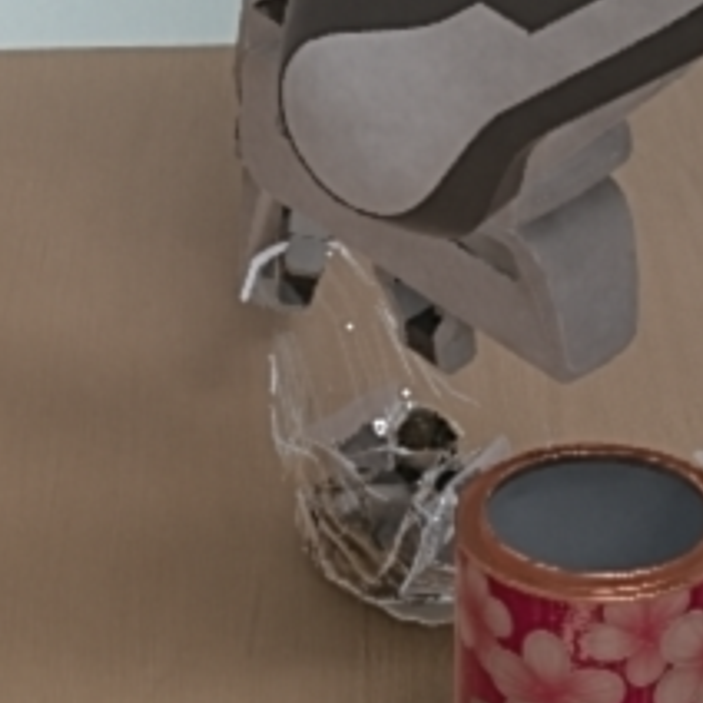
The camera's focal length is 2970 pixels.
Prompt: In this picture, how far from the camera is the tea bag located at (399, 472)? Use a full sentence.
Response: The tea bag located at (399, 472) is at a depth of 1.30 m.

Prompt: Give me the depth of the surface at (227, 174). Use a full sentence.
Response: The surface at (227, 174) appears at a camera distance of 1.69 m.

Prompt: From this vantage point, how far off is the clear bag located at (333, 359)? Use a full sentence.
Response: The camera is separated from the clear bag located at (333, 359) by 1.38 m.

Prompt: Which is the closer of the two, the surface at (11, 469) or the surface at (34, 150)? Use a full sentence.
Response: The nearer to the camera, of the surface at (11, 469) and the surface at (34, 150), is the surface at (11, 469).

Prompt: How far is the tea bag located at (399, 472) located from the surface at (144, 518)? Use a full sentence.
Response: The distance separating the tea bag located at (399, 472) and the surface at (144, 518) is roughly 0.14 m.

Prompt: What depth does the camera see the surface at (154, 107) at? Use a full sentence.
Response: The distance between the lens and the surface at (154, 107) is 1.77 m.

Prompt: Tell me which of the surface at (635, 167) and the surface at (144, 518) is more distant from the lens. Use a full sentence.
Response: Out of the surface at (635, 167) and the surface at (144, 518), the one further from the camera is the surface at (635, 167).

